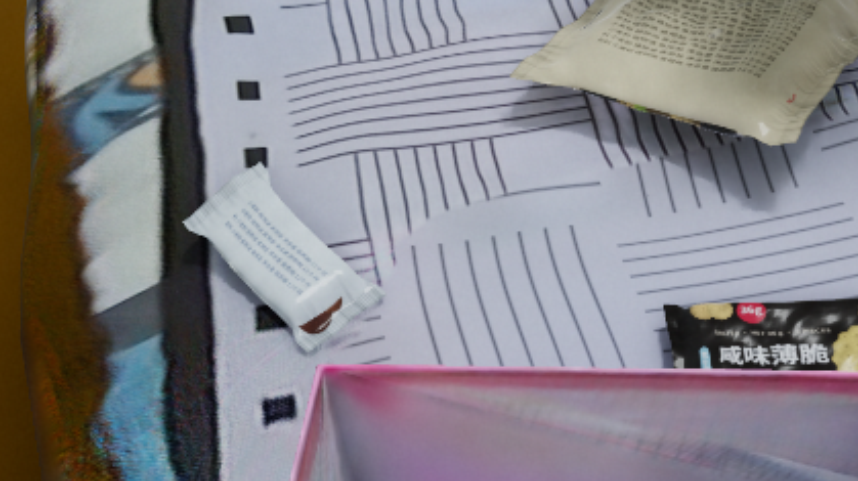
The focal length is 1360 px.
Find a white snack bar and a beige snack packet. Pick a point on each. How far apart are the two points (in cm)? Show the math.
White snack bar: pixel (283, 267), depth ≈ 62.6 cm
Beige snack packet: pixel (764, 33), depth ≈ 70.6 cm
Gap in the image plane ≈ 25.9 cm
Depth gap = 70.6 - 62.6 = 8.0 cm
Total distance = sqrt(gap in the image plane^2 + depth gap^2) = sqrt(25.9^2 + 8.0^2) = 27.1 cm
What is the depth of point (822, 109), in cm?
73.2
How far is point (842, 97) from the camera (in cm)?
73.8
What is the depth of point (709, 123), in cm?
67.6
